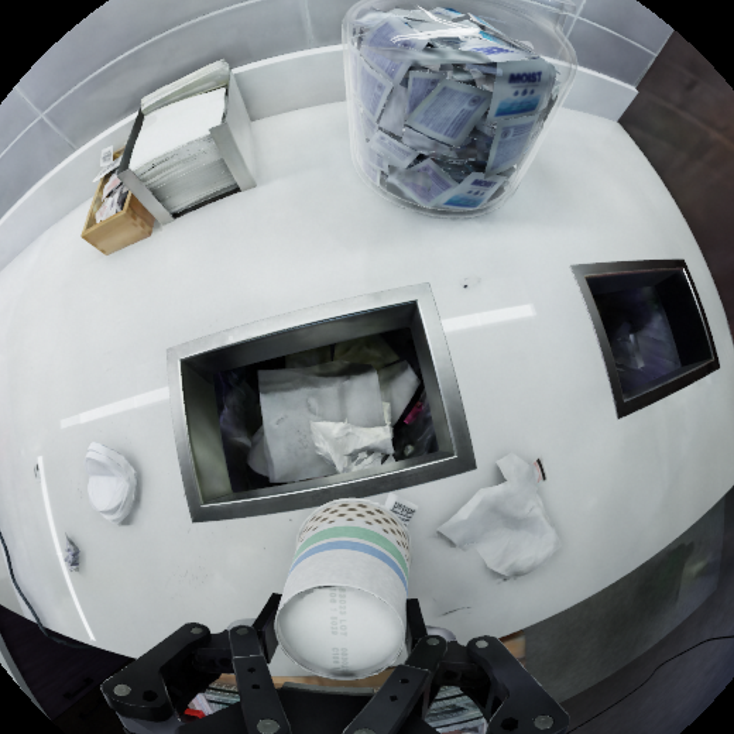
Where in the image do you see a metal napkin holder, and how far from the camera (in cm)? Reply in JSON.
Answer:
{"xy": [233, 139], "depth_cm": 26.2}

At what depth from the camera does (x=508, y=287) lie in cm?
31.1

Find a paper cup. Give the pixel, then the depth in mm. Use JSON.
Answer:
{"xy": [346, 589], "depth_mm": 116}

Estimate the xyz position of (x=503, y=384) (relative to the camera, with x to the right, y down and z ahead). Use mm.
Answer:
(132, 16, 291)

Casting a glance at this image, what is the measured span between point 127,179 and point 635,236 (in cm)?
66.6

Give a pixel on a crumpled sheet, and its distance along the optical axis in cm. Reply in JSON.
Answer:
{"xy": [513, 517], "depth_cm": 25.5}

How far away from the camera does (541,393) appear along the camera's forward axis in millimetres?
288

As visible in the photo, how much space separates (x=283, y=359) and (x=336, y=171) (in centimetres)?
37.9

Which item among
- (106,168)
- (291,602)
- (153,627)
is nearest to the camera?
(291,602)

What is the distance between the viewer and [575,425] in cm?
28.0

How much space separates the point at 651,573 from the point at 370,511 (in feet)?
6.194

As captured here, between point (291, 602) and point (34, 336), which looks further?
point (34, 336)

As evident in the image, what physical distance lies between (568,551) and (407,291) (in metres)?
0.324

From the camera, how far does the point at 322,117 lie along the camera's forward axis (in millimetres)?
375

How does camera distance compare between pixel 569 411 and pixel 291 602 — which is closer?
pixel 291 602

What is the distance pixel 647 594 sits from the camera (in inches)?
35.47

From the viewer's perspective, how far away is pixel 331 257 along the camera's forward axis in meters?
0.321

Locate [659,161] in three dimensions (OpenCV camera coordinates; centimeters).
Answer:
(56.1, -41.2, 34.2)

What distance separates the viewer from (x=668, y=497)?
255 millimetres

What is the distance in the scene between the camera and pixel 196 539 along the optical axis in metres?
0.265
